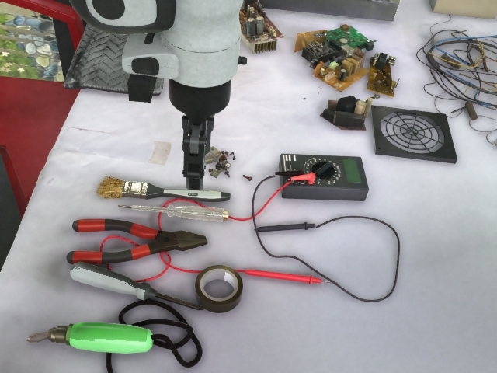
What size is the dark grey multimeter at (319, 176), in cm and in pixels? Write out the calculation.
Physical span ≈ 13.5 cm
Endpoints: (279, 175), (366, 178)
Span in the image = √((366 - 279)² + (178 - 175)²) = 87 px
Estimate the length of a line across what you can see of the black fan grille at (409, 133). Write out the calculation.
Physical span ≈ 14.4 cm
Endpoints: (372, 129), (452, 139)
Span in the image = √((452 - 372)² + (139 - 129)²) = 81 px
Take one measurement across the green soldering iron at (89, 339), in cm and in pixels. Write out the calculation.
Physical span ≈ 3.1 cm
Endpoints: (89, 350), (90, 322)
Span in the image = √((90 - 89)² + (350 - 322)²) = 28 px
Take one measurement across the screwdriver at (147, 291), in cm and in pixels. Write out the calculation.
Physical span ≈ 17.8 cm
Endpoints: (70, 268), (204, 308)
Span in the image = √((204 - 70)² + (308 - 268)²) = 140 px
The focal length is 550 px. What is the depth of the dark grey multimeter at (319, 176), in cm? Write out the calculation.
Depth = focal length · physical span / span in the image = 550 · 13.5 / 87 = 85.3 cm
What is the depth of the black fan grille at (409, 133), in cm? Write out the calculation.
Depth = focal length · physical span / span in the image = 550 · 14.4 / 81 = 97.8 cm
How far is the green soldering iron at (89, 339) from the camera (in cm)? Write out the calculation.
Depth = focal length · physical span / span in the image = 550 · 3.1 / 28 = 60.9 cm
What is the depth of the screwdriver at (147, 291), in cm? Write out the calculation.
Depth = focal length · physical span / span in the image = 550 · 17.8 / 140 = 69.9 cm
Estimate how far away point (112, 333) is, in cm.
64.2
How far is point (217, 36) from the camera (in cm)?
58.1
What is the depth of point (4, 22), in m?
2.128
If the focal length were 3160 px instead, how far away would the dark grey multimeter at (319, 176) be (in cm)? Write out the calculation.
Depth = focal length · physical span / span in the image = 3160 · 13.5 / 87 = 490.3 cm
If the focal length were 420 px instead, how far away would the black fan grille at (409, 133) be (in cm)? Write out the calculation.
Depth = focal length · physical span / span in the image = 420 · 14.4 / 81 = 74.7 cm
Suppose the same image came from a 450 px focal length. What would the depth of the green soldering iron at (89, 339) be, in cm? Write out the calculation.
Depth = focal length · physical span / span in the image = 450 · 3.1 / 28 = 49.8 cm
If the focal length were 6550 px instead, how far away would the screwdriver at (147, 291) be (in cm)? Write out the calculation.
Depth = focal length · physical span / span in the image = 6550 · 17.8 / 140 = 832.8 cm
